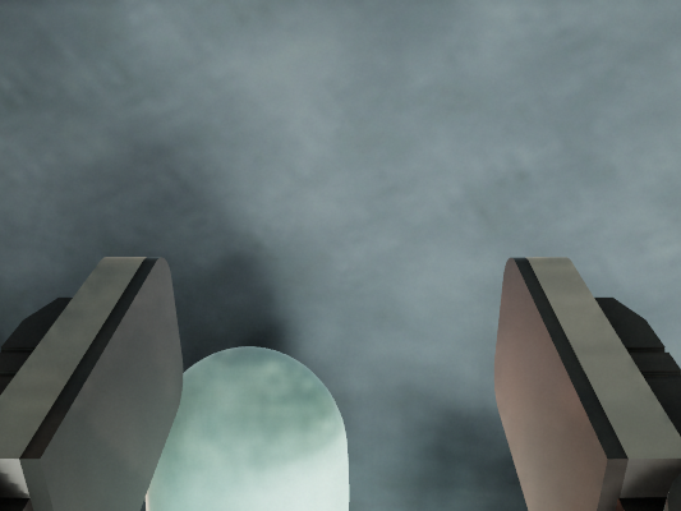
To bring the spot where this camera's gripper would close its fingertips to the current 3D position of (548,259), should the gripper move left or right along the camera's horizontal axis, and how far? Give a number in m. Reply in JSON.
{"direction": "right", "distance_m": 0.025}

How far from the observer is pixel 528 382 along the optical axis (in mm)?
77

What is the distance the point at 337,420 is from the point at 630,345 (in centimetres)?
4.8

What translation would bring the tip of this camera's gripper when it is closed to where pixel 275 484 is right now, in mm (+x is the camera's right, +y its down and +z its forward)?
(-8, 20, 10)

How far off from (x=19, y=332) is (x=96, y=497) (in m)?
0.022

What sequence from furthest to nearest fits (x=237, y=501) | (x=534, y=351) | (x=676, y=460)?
(x=237, y=501) > (x=534, y=351) > (x=676, y=460)

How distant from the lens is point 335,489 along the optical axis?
4.10 inches

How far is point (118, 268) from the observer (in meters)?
0.082

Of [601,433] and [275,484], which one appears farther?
[275,484]

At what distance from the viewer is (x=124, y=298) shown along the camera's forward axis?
0.076 metres

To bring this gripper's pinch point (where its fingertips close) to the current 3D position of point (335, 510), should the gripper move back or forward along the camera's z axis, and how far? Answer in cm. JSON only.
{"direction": "forward", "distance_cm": 1.7}

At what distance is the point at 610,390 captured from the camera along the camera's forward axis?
2.39 inches

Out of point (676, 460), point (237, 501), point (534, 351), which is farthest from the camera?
point (237, 501)

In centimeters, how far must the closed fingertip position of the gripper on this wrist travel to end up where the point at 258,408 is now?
1.9

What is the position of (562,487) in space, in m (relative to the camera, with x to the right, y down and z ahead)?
(0.020, 0.021, 0.065)

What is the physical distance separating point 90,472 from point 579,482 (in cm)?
4.3

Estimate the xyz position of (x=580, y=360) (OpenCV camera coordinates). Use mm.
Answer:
(22, 10, 65)

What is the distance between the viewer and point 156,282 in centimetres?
8.4

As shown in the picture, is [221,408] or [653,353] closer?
[653,353]

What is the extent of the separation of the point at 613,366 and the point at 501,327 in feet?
0.087

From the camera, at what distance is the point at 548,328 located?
0.228 ft

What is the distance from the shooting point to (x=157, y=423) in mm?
85

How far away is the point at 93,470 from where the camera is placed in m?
0.065

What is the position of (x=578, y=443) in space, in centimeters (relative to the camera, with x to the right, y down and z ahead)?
(2.0, 1.6, 6.0)

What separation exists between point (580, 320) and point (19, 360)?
57 mm

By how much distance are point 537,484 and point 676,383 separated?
0.69 inches

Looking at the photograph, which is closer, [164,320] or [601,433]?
[601,433]
